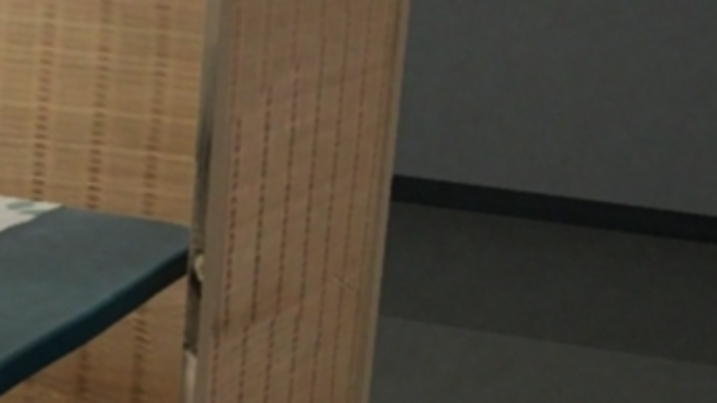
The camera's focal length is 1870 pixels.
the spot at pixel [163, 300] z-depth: 213 centimetres
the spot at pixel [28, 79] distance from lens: 209 centimetres
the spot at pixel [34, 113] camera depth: 210 centimetres
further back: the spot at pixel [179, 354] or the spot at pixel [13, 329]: the spot at pixel [179, 354]
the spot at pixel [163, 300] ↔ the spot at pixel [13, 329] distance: 69 centimetres
